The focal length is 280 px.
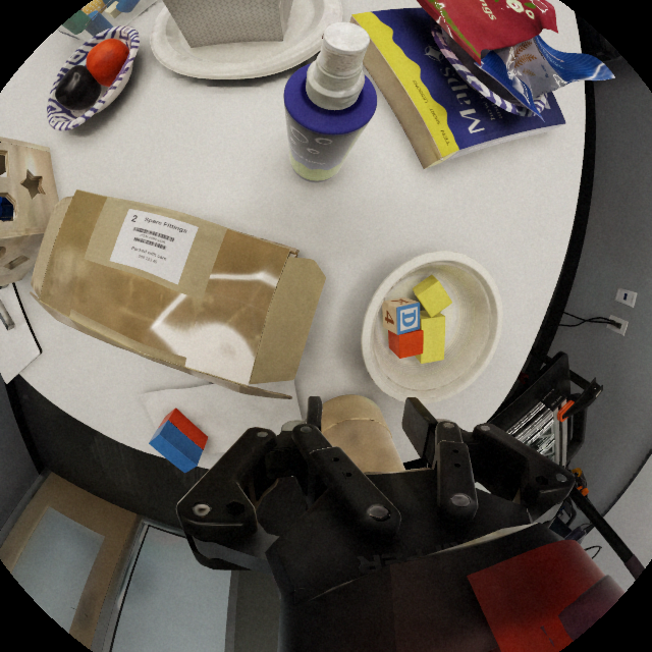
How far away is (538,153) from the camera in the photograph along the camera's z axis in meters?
0.25

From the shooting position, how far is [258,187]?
0.801 ft

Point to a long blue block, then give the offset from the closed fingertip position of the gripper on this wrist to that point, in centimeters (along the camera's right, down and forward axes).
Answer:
[184, 449], offset (-18.7, 9.4, 10.8)

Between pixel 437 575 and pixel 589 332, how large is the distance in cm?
159.3

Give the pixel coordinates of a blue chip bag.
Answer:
(503, 70)

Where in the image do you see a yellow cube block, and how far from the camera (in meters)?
[436,300], 0.257 meters

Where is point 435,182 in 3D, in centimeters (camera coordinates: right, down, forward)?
(11.9, -15.6, 25.7)

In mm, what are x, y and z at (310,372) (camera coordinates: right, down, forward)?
(-18, 53, 312)

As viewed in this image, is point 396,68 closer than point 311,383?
Yes

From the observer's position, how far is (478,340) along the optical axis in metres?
0.27

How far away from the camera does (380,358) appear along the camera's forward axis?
0.907 feet

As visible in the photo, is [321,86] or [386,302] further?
[386,302]

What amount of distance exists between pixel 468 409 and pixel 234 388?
32.4 cm

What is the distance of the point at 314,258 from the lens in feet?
0.89

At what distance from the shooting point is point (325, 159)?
0.17 m

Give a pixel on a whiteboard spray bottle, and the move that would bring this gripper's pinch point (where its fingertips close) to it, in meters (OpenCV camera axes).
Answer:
(313, 160), offset (-0.031, -0.168, 0.007)

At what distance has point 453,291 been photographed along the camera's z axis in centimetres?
28.7

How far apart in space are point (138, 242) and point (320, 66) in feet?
0.66

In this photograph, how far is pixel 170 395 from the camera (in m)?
0.30

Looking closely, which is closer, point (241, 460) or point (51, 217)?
point (241, 460)

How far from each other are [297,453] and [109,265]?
22.4 cm

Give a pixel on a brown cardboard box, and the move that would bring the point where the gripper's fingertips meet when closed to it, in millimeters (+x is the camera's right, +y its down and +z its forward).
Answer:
(138,297), offset (-180, -74, 31)
